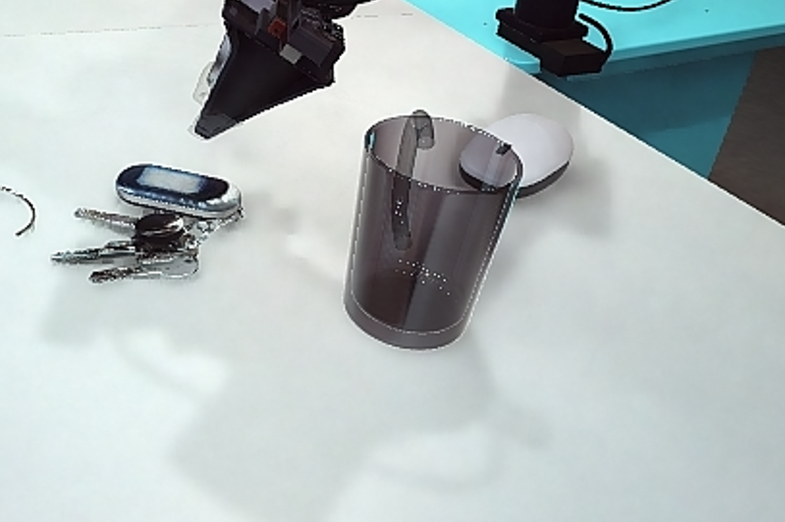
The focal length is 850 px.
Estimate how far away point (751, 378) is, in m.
0.440
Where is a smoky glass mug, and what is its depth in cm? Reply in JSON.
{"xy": [431, 208], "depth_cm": 37.0}
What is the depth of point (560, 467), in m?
0.366
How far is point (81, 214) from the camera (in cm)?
46.9
